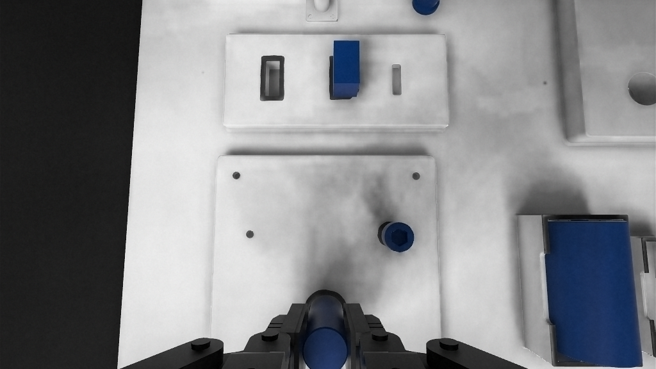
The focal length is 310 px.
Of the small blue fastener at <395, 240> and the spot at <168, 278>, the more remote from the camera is the spot at <168, 278>.
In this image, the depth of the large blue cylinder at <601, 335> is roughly 0.124 m.
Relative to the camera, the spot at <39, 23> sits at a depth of 0.178 m.
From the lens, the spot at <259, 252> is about 0.150 m away.
